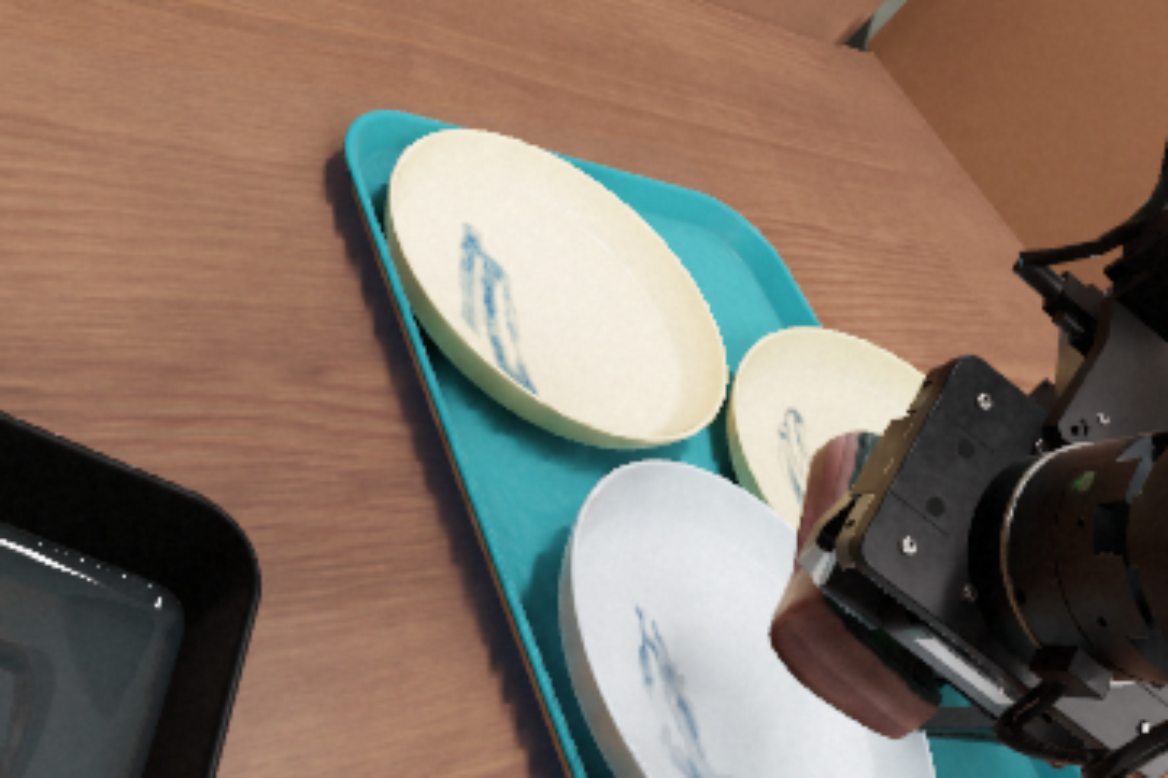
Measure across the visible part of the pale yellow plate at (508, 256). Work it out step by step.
Actual size ≈ 18.3 cm
Opposite edges: (398, 161), (703, 428)
Apparent size = √((703 − 398)² + (428 − 161)²) = 405 px
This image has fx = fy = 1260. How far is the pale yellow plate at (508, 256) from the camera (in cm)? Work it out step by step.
Depth = focal length × actual size ÷ apparent size = 1260 × 18.3 ÷ 405 = 56.9 cm
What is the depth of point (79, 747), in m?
0.323
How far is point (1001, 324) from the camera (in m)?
0.950
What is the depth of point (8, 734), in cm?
31.3
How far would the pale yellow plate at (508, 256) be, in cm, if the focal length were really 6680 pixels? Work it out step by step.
Depth = focal length × actual size ÷ apparent size = 6680 × 18.3 ÷ 405 = 301.8 cm
